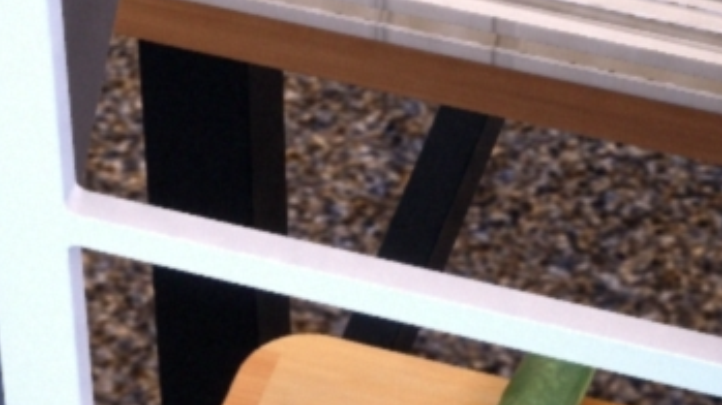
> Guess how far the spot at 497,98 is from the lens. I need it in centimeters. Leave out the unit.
126.6
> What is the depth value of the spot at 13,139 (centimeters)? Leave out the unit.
72.3
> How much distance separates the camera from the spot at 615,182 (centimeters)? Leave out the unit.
194.9
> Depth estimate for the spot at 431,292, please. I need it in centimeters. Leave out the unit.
71.9
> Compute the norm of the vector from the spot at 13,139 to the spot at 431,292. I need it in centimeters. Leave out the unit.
7.2
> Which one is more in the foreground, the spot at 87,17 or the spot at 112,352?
spot at 87,17
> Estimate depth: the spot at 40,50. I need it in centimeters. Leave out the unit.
70.6
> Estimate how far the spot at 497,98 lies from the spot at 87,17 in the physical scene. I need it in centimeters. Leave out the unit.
50.1
